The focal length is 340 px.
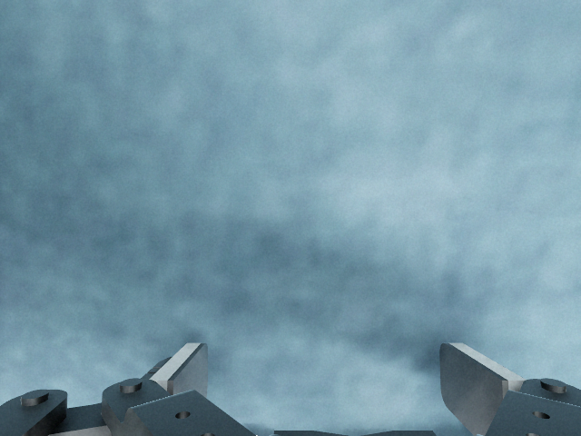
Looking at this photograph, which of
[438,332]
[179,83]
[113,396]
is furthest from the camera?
[438,332]

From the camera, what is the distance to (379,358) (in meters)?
0.133

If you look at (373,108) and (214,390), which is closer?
(373,108)

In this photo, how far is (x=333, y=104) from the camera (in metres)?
0.110

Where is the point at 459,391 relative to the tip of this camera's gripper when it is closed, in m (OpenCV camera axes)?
(0.043, 0.000, -0.020)

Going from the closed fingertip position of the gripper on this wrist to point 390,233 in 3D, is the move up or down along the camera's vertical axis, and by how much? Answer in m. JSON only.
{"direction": "up", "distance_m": 0.051}

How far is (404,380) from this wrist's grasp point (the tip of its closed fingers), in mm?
34

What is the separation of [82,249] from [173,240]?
3.4 cm

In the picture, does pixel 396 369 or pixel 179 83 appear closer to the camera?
pixel 179 83

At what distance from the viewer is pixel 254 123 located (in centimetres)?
11.2

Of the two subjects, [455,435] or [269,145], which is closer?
[269,145]

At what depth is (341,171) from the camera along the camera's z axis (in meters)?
0.115

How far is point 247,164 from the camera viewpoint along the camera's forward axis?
0.115 meters

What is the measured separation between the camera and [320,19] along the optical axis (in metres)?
0.104

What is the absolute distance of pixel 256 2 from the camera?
0.103 m

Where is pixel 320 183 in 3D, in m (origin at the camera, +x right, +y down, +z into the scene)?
(0.010, -0.012, 0.116)

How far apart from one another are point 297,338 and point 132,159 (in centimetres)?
8.9

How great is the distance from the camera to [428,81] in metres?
0.108

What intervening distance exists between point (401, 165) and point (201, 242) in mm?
75

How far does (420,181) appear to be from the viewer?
11.5cm

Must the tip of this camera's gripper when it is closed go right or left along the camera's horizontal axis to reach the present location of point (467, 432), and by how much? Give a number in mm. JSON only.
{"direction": "right", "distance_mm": 61}

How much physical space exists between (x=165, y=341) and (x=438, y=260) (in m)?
0.108

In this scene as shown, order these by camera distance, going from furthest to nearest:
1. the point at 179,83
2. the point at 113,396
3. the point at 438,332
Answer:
the point at 438,332
the point at 179,83
the point at 113,396

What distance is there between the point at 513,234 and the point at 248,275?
0.096 meters

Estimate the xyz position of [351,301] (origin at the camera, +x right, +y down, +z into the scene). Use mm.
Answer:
(23, 31, 127)

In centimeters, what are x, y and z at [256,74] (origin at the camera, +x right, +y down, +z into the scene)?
(-1.1, -4.6, 10.8)

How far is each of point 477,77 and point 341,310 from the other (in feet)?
0.298
